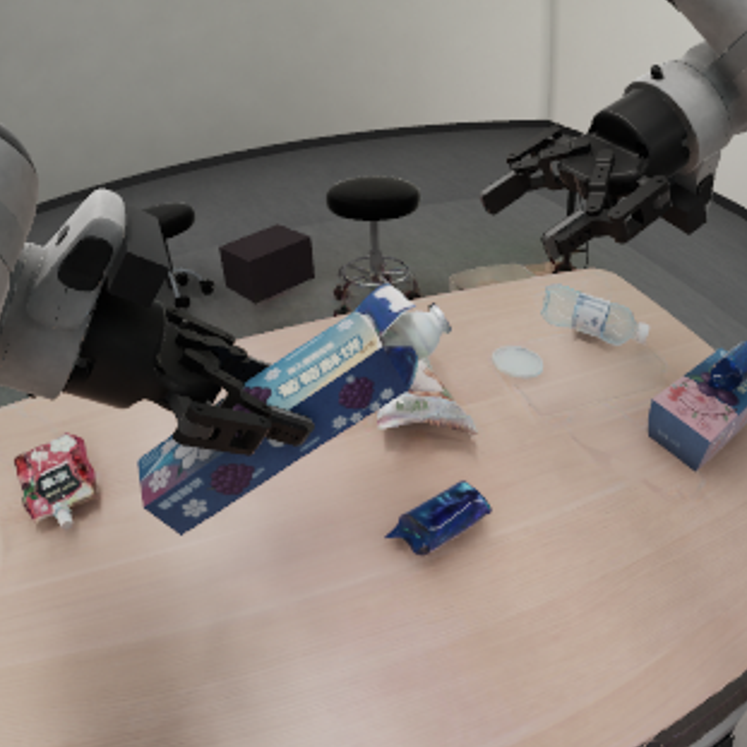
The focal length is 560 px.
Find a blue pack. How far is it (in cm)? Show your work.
Position in the image: (426, 517)
Edges: (406, 540), (480, 494)
Apparent size = √((480 − 406)² + (540 − 494)²) = 87 px
Physical size ≈ 8.4 cm
Depth = focal length × physical size / apparent size = 560 × 8.4 / 87 = 54.1 cm
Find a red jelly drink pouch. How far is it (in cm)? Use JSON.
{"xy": [63, 469], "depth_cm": 61.6}
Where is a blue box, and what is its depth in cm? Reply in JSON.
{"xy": [342, 356], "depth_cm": 39.3}
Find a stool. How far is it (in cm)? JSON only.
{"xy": [378, 193], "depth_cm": 173.0}
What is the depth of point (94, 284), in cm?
28.0
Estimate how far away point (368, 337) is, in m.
0.39
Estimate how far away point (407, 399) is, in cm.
61.9
